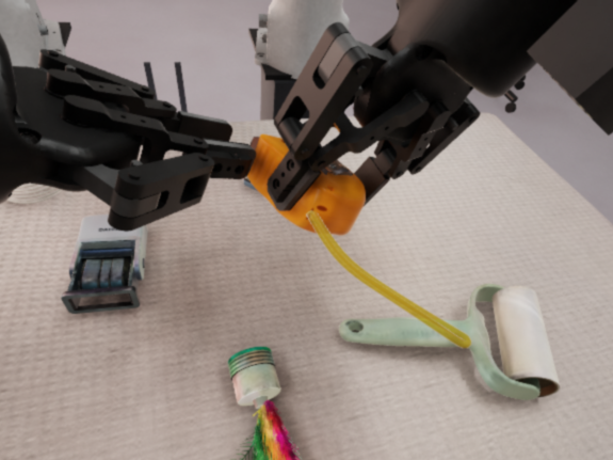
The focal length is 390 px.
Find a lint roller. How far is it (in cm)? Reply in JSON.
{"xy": [517, 329], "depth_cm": 35.8}
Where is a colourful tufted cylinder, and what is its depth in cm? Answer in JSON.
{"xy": [257, 364], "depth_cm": 30.9}
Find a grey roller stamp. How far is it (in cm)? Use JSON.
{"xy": [117, 271], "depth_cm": 36.1}
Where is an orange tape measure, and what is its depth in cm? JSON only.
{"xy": [324, 206], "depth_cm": 23.4}
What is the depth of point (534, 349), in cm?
34.1
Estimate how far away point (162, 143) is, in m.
0.197
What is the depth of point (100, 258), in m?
0.368
